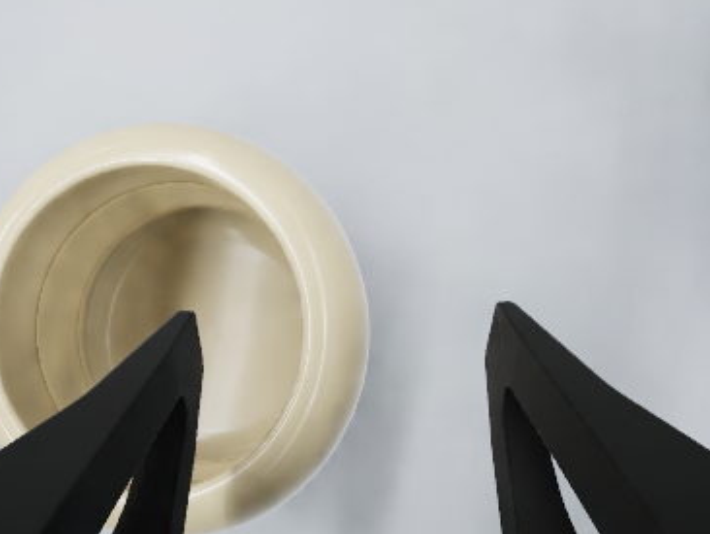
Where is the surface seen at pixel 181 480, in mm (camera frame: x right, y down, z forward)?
(-28, 35, 102)

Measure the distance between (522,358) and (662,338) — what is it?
17.6 centimetres

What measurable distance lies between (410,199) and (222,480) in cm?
13.8

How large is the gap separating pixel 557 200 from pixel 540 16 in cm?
7.9

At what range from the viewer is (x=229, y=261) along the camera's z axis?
237mm

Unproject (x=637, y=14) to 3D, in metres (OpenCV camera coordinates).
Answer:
(0.123, -0.107, 0.257)

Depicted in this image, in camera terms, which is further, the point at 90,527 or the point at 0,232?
the point at 0,232

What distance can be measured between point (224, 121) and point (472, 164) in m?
0.096

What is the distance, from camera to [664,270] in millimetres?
244

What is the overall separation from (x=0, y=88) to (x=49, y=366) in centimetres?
13.3

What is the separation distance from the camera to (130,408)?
7.8 cm

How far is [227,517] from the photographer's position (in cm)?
14.2

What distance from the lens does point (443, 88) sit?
0.251 meters

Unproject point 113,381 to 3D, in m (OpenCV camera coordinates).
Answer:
(-0.032, 0.015, 0.084)

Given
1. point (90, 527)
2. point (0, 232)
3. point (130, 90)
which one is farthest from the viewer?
point (130, 90)

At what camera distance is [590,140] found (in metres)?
0.250

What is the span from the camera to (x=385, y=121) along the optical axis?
25.0 centimetres

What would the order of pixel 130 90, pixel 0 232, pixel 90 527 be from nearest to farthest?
pixel 90 527 → pixel 0 232 → pixel 130 90

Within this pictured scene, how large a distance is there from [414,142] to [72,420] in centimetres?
19.5

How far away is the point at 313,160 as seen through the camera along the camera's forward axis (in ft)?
0.812

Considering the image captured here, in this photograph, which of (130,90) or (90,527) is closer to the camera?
(90,527)

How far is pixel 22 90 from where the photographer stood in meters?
0.250
